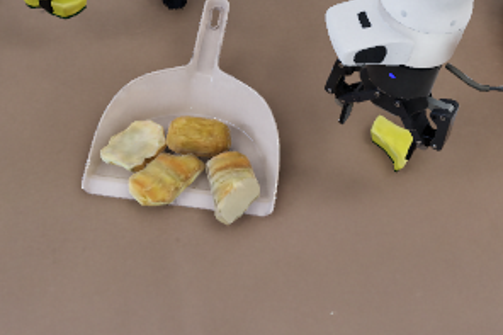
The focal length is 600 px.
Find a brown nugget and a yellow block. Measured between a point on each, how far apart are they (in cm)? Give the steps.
Brown nugget: pixel (203, 138), depth ≈ 73.6 cm
Yellow block: pixel (63, 9), depth ≈ 76.8 cm
Difference across the image ≈ 24.7 cm
Depth difference = 76.8 - 73.6 = 3.2 cm
Total distance = sqrt(difference across the image^2 + depth difference^2) = sqrt(24.7^2 + 3.2^2) = 24.9 cm
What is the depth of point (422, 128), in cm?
67.4
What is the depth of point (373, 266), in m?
0.701
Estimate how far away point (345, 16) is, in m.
0.574
